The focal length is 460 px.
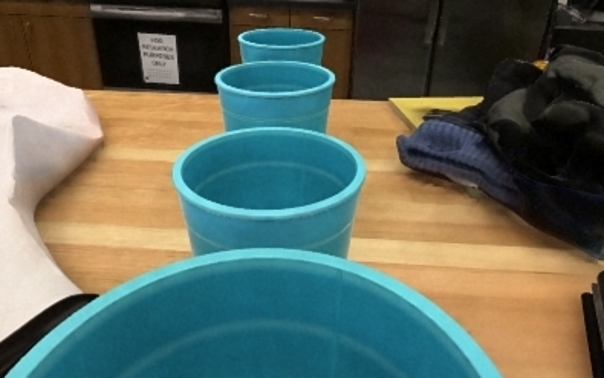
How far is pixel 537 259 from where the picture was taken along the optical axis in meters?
0.321

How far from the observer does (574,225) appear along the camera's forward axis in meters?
0.307

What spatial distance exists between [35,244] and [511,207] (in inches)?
13.13

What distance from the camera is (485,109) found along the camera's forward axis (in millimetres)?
439

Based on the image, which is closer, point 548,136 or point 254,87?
point 254,87

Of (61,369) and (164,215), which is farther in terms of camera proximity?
(164,215)

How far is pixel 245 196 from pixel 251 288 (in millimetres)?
127

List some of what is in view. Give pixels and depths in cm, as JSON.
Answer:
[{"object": "crumpled dark fabric", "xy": [566, 208], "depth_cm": 30.5}]

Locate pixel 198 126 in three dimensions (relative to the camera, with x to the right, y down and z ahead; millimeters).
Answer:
(-118, -73, 516)

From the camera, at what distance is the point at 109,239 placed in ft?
1.091

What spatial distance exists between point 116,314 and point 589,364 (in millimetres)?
253

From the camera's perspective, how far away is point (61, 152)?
0.384m

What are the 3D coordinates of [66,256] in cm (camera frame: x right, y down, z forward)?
(-15.9, 4.4, 31.6)

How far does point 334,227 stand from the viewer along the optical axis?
0.166 m

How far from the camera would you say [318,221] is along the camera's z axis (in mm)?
159

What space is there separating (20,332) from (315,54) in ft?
0.911

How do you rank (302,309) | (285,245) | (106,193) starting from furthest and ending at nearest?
(106,193), (285,245), (302,309)

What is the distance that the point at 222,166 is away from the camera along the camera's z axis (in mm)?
209
